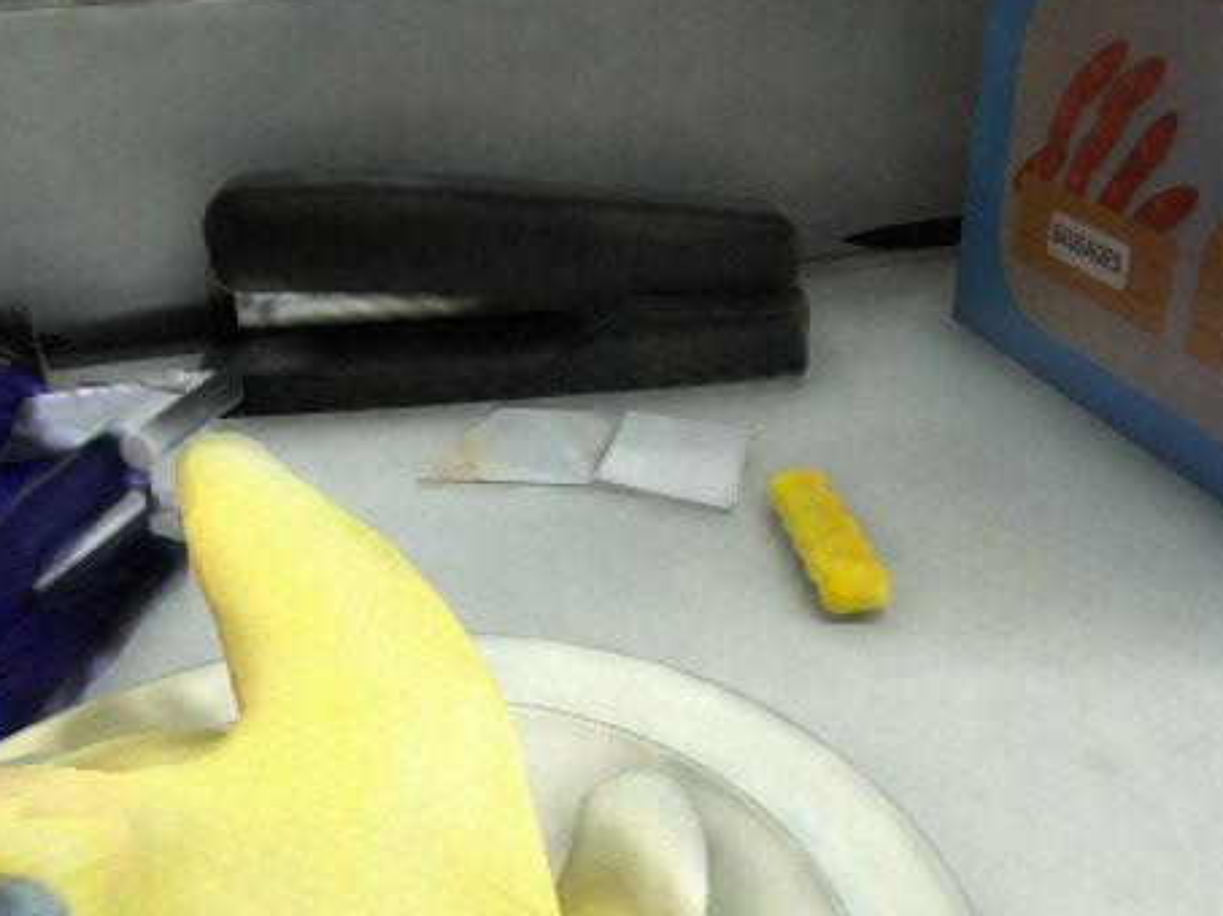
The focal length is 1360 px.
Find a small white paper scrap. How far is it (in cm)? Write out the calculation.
Pixel: (579, 449)
Opposite edges: (465, 438), (744, 470)
Size in the image = √((744 - 465)² + (470 - 438)²) = 281 px
True size ≈ 7.2 cm
Distance = focal length · true size / size in the image = 1360 · 7.2 / 281 = 34.8 cm
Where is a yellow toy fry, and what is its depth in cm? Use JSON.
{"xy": [840, 574], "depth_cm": 26.0}
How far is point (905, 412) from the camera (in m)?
0.350
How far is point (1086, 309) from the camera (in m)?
0.338
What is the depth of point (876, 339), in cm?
39.6
